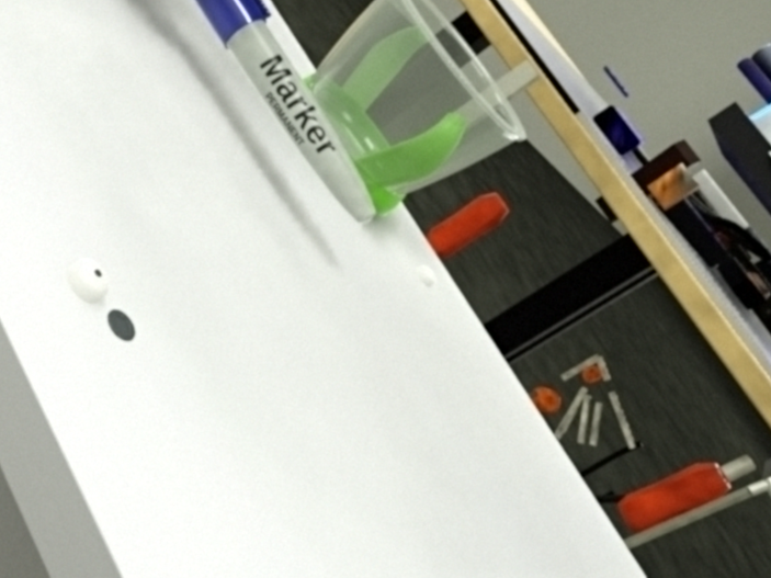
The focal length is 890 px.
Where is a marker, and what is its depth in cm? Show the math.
Location: (253, 60)
Edges: (241, 28), (369, 220)
Size in pixels = sqrt((369 - 241)**2 + (220 - 28)**2) = 231 px
Real size ~ 8.1 cm
Depth = focal length * real size / size in pixels = 890 * 8.1 / 231 = 31.2 cm
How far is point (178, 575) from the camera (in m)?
0.167
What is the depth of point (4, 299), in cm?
17.6
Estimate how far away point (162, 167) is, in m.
0.264
